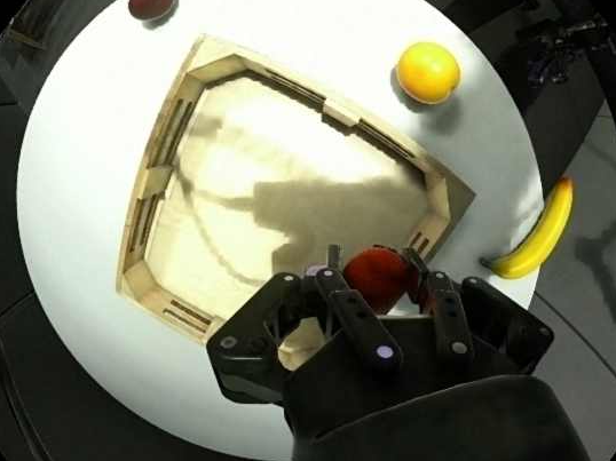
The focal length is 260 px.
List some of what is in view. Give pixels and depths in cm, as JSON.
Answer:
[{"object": "yellow banana", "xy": [558, 213], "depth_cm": 21.5}, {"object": "dark red plum", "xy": [158, 4], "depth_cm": 16.2}, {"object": "round yellow fruit", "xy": [436, 65], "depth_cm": 16.0}]

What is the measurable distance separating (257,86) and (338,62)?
0.270ft

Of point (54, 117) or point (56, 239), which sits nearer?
point (54, 117)

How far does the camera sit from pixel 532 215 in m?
0.249

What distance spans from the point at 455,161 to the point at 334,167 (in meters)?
0.132

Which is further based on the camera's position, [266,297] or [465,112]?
[465,112]

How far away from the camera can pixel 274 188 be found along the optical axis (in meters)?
0.251

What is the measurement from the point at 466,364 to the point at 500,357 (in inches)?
0.79

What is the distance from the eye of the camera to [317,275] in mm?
118

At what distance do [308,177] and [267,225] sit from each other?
66mm

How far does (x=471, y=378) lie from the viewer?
0.059 metres

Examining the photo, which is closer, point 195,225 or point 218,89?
point 218,89

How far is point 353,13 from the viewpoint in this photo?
192 mm

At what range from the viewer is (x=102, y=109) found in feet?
0.744

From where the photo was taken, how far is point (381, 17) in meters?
0.192

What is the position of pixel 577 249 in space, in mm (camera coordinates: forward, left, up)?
(629, -1104, -58)

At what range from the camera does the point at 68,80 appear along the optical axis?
0.208 meters

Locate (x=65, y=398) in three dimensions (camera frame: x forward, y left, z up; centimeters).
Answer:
(36.5, 67.7, -45.3)
